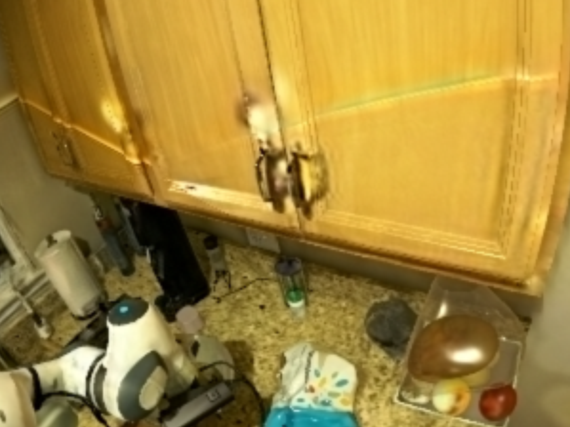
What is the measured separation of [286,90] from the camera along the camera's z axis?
1.546 feet

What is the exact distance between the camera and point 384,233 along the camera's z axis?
0.507m

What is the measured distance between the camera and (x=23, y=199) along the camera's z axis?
1183 mm

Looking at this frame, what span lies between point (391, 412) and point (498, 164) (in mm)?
676

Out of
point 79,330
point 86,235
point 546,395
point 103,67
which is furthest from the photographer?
point 86,235

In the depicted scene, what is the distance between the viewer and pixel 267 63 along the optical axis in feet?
1.560

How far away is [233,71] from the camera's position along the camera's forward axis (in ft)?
1.692

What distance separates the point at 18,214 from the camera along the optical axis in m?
1.171

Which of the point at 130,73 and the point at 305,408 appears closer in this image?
the point at 130,73

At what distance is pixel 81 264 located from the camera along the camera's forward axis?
4.086 feet

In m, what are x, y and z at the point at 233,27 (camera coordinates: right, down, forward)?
(-0.073, -0.243, 0.463)

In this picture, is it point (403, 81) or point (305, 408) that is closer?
point (403, 81)

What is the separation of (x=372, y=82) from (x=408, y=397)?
70.5 centimetres

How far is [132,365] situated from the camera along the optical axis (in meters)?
0.480

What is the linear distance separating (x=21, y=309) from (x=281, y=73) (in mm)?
1365

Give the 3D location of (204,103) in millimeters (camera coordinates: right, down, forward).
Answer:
(-129, -172, 583)

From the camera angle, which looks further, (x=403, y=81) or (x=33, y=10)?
(x=33, y=10)

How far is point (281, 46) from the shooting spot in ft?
1.443

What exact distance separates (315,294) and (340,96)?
2.777 feet

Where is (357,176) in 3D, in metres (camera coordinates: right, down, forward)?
(0.094, -0.049, 0.493)

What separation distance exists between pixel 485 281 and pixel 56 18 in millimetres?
1013

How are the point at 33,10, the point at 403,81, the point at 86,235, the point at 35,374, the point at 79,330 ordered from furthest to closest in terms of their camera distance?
the point at 86,235
the point at 79,330
the point at 33,10
the point at 35,374
the point at 403,81

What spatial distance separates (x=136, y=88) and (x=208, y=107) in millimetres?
183
